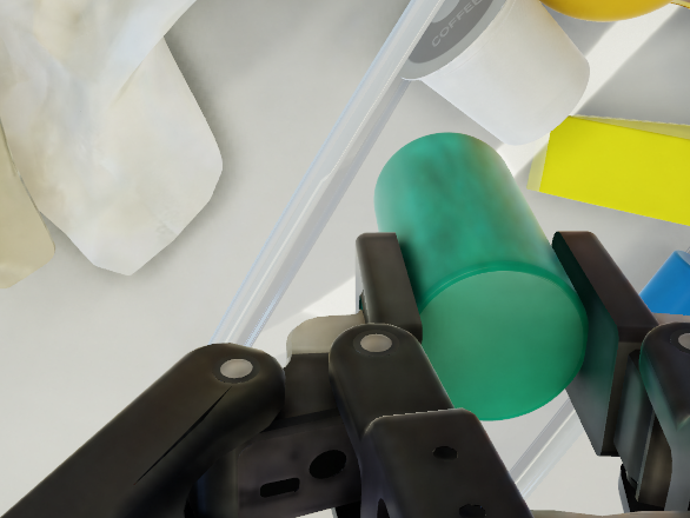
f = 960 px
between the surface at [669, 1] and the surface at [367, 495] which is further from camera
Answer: The surface at [669, 1]
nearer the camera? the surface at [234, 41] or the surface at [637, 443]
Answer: The surface at [637, 443]
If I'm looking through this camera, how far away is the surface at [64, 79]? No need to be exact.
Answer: 12 in
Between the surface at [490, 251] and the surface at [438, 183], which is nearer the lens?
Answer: The surface at [490, 251]
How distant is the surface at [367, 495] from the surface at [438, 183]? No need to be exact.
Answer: 3 in
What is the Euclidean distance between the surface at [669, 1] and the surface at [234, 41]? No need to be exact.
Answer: 6 in
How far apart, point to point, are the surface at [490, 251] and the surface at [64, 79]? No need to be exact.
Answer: 8 in
